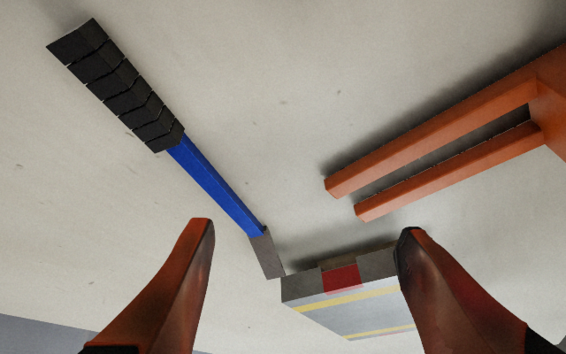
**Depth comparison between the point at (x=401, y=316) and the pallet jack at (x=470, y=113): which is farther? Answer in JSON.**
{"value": "point at (x=401, y=316)"}

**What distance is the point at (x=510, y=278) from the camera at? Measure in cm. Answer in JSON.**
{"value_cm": 33.9}

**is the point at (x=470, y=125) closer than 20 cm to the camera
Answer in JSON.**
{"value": true}

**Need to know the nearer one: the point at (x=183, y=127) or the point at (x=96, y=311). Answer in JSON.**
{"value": "point at (x=183, y=127)"}

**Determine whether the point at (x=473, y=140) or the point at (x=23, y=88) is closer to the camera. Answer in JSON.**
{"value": "point at (x=23, y=88)"}

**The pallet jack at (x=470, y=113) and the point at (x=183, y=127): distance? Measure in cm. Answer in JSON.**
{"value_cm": 14.9}

